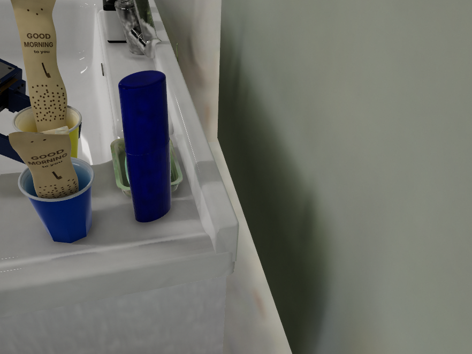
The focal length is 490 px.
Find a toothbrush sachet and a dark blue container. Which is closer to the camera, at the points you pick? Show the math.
Toothbrush sachet: pixel (55, 154), depth ~ 44.7 cm
Dark blue container: pixel (143, 105), depth ~ 49.7 cm
Comparison: 44.7 < 49.7
Answer: toothbrush sachet
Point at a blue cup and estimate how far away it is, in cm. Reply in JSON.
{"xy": [69, 221], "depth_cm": 53.7}
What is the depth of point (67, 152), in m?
0.456
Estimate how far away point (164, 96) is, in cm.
51.4
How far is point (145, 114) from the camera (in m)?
0.504
